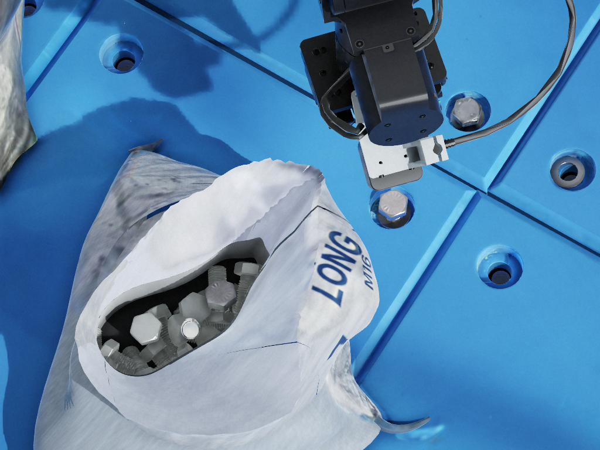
Operator: From this vantage point, how far off is the silver washer near (573,160)?
1: 4 feet
2: 7 feet
Robot: 2
Operator: Next, the distance between the spot at pixel (77,254) and the silver bolt near (388,204).
Robot: 1 foot.
Operator: Distance, the spot at pixel (200,130) to the silver washer near (573,160)?
1: 2 feet
2: 1 foot
Robot: 2
Operator: What depth does the camera see the spot at pixel (516,185) at?
1: 7 feet
2: 4 feet
Robot: 1
Operator: Report the point-to-point distance between the spot at pixel (516,185) and the spot at pixel (195,280).
Robot: 1 foot.
Operator: What's the range from the camera to the silver bolt near (388,204)?
1: 7 feet
2: 4 feet
3: 11 feet
Robot: 1
Operator: Tell me how far into the scene the spot at pixel (195,280) sits, measured from the camera.
1: 12 feet
2: 7 feet
Robot: 2
Operator: Are the camera and the spot at pixel (77,254) separated by more than 15 feet?
1: Yes
2: No
Robot: 2
